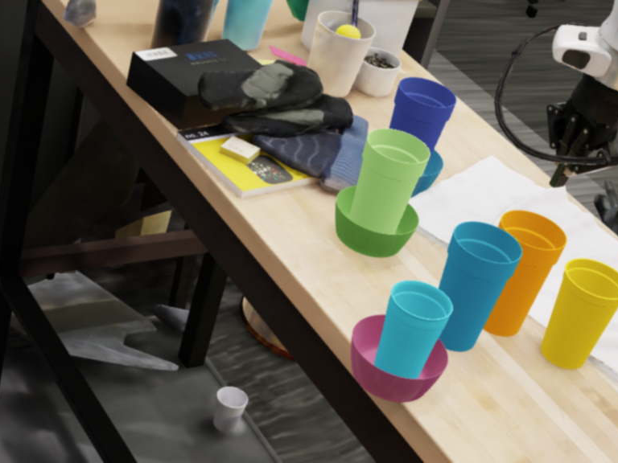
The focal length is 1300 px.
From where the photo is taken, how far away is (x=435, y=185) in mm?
1982

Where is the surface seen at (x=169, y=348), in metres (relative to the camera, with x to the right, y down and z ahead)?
(-0.340, 0.285, 3.158)

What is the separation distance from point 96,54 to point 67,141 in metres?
0.85

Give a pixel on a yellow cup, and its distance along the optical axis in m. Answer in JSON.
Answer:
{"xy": [573, 342], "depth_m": 1.651}

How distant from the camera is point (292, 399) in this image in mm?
3112

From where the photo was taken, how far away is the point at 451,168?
2.06 metres

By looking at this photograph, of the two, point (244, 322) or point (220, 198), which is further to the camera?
point (244, 322)

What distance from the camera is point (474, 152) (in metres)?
2.13

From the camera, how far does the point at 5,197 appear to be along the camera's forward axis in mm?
2541

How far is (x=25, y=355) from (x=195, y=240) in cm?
49.8

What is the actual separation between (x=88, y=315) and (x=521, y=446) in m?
1.71

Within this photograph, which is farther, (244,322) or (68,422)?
(244,322)

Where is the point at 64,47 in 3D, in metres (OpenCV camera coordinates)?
(-0.421, -0.317, 2.238)

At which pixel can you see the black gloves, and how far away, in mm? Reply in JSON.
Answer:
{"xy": [276, 108], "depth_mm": 1964}

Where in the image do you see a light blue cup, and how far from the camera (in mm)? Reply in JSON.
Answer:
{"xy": [411, 330], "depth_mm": 1487}

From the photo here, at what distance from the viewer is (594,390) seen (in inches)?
65.21

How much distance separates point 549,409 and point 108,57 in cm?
93.0

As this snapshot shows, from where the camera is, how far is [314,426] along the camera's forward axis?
3.05 meters

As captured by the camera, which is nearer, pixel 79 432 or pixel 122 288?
pixel 79 432

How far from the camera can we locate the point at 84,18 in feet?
6.97

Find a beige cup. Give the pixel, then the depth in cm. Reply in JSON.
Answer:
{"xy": [330, 43], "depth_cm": 209.9}
